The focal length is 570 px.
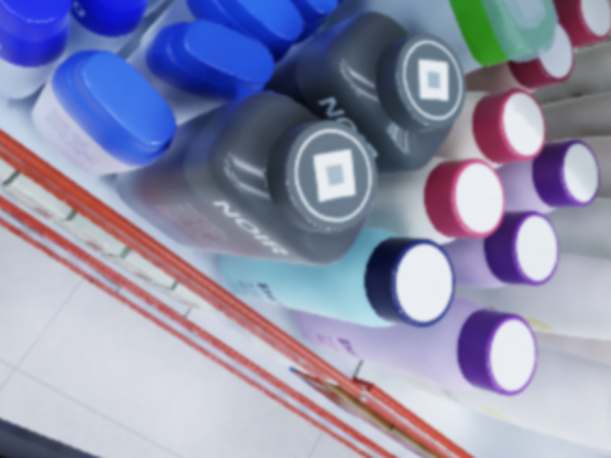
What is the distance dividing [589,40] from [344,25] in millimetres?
158

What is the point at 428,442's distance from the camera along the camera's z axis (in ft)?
1.542

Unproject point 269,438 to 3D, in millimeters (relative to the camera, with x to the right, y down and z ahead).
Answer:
(-68, 411, 1224)

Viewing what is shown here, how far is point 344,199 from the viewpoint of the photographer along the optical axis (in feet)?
0.650

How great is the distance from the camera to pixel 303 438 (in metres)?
1.266

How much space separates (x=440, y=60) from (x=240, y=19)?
0.087 meters

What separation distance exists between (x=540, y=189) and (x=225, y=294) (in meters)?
0.182

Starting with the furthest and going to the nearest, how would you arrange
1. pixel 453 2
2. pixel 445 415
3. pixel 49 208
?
pixel 49 208 > pixel 445 415 > pixel 453 2

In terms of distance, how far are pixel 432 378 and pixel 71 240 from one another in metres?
0.449

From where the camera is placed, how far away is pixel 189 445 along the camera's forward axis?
1136mm

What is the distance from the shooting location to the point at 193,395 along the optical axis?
113.8cm

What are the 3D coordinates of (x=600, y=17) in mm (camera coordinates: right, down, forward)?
(165, -117, 300)

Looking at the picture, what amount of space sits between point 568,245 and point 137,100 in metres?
0.279

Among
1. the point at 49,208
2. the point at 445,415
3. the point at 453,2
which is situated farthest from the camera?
the point at 49,208

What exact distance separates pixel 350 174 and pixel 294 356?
0.765 feet

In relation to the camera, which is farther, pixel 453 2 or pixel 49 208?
pixel 49 208

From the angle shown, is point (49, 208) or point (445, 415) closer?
point (445, 415)

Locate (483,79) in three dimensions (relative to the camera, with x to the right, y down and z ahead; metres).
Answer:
(0.096, -0.080, 0.296)

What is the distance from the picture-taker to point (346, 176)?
198 mm

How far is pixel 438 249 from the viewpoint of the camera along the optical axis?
0.234 m

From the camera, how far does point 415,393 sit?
1.416 feet

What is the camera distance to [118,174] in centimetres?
31.0
